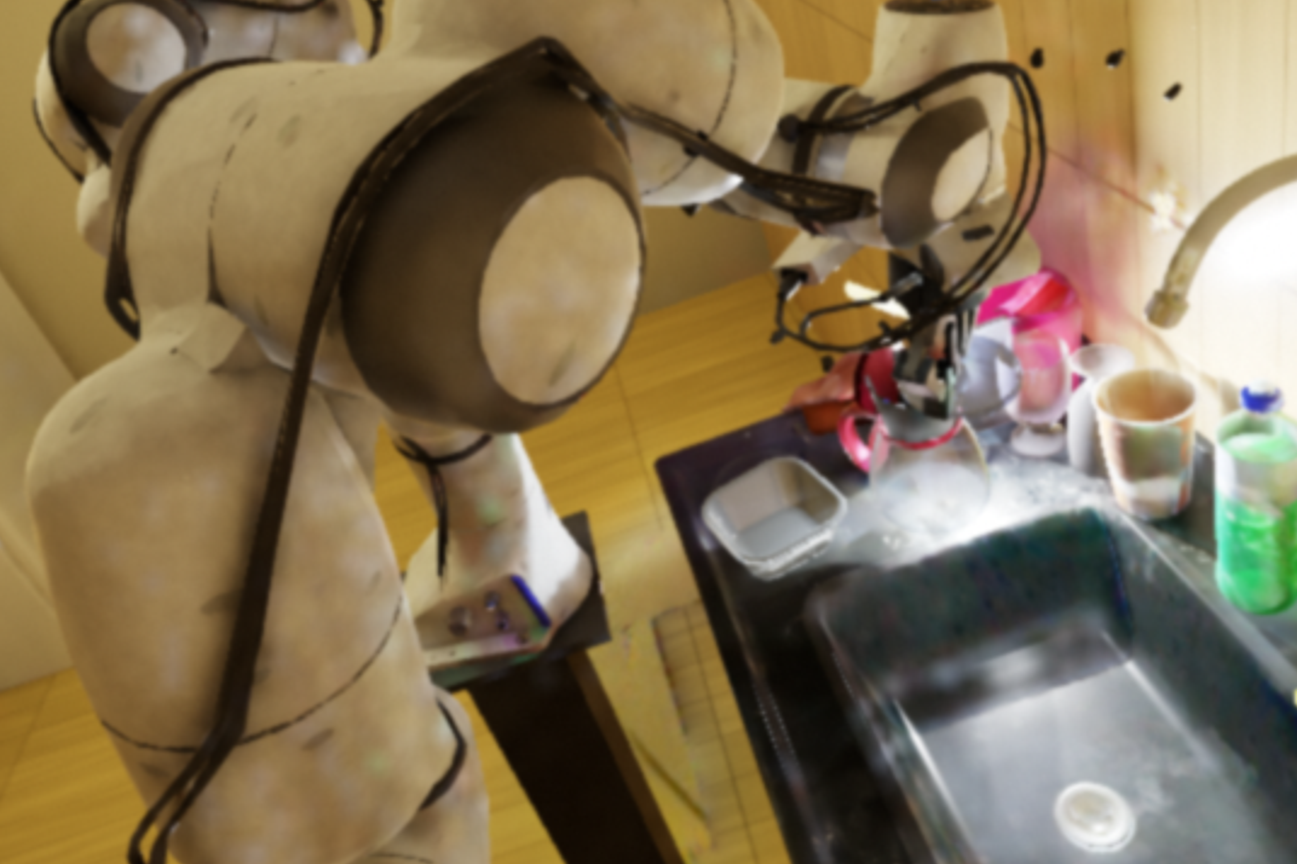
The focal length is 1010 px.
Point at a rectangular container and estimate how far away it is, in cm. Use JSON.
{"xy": [792, 523], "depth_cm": 108.0}
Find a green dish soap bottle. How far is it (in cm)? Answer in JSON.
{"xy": [1244, 473], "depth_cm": 76.1}
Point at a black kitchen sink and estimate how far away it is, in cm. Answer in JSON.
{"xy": [1070, 637], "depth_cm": 98.7}
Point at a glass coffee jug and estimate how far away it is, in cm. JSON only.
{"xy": [920, 502], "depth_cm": 98.8}
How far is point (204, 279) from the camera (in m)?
0.319
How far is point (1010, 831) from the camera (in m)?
0.854
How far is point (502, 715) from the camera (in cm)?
111.5
